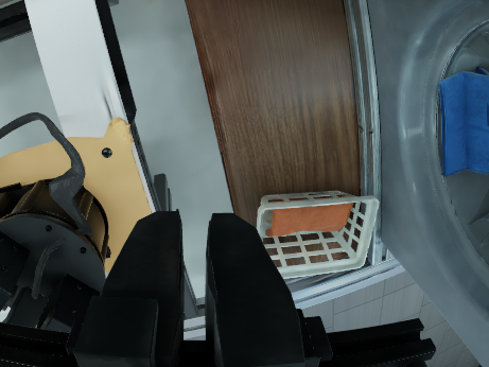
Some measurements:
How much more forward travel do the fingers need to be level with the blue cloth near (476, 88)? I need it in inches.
approximately 7.4in
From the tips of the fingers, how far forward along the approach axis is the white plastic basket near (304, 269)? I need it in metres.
approximately 0.250m
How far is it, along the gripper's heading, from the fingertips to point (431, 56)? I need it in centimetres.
approximately 21.5cm
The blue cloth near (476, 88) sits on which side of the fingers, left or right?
right
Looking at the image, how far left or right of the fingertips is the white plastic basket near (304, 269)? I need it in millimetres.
right 128mm
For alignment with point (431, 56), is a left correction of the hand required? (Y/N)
N
